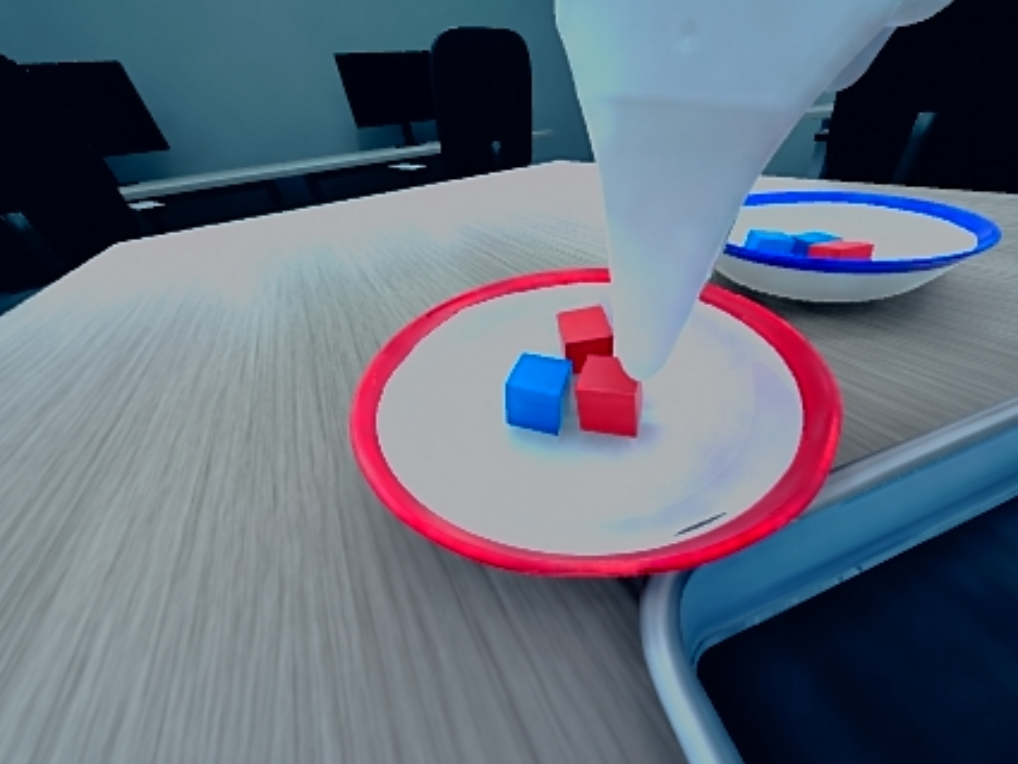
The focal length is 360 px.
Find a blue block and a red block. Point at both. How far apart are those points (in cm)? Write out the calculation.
Blue block: pixel (544, 401), depth ≈ 11.9 cm
Red block: pixel (609, 386), depth ≈ 11.5 cm
Offset in the image plane ≈ 2.1 cm
Depth offset = 11.9 − 11.5 = 0.4 cm
Distance = √(offset in the image plane² + depth offset²) = √(2.1² + 0.4²) = 2.1 cm
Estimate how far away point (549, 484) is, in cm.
10.8
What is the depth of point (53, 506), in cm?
13.2
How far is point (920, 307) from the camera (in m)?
0.186
